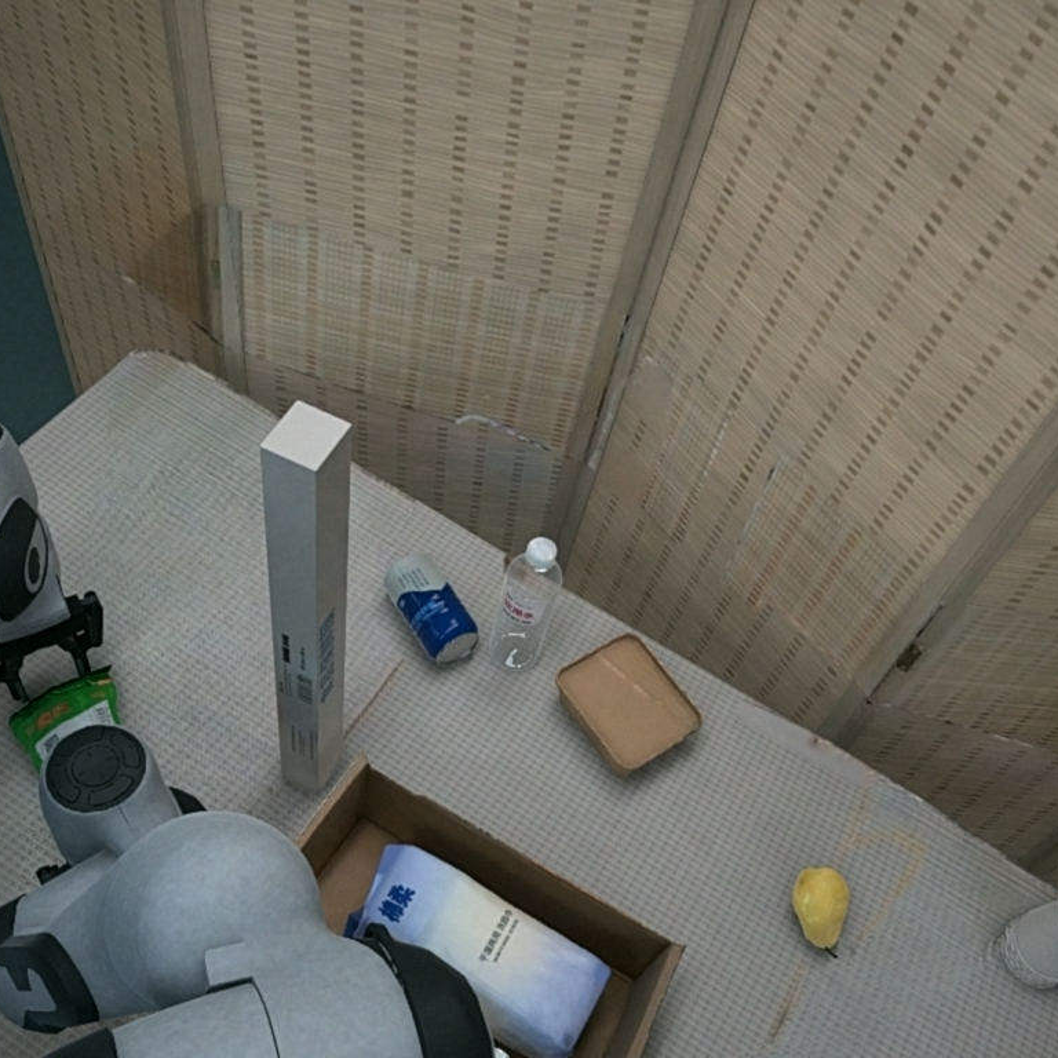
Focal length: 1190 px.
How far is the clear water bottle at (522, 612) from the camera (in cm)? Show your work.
Physical span ≈ 5.8 cm
Edges: (498, 606), (549, 620)
Apparent span = √((549 - 498)² + (620 - 606)²) = 53 px
Depth = focal length × physical span / apparent span = 1190 × 5.8 / 53 = 130.2 cm
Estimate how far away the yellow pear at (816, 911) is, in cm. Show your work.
Physical span ≈ 7.5 cm
Edges: (811, 940), (826, 868)
Apparent span = √((826 - 811)² + (940 - 868)²) = 74 px
Depth = focal length × physical span / apparent span = 1190 × 7.5 / 74 = 120.6 cm
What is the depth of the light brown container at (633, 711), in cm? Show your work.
Physical span ≈ 14.2 cm
Edges: (588, 651), (664, 752)
Apparent span = √((664 - 588)² + (752 - 651)²) = 126 px
Depth = focal length × physical span / apparent span = 1190 × 14.2 / 126 = 134.1 cm
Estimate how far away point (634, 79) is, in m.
1.25
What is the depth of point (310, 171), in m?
1.39
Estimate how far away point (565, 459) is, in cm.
175.7
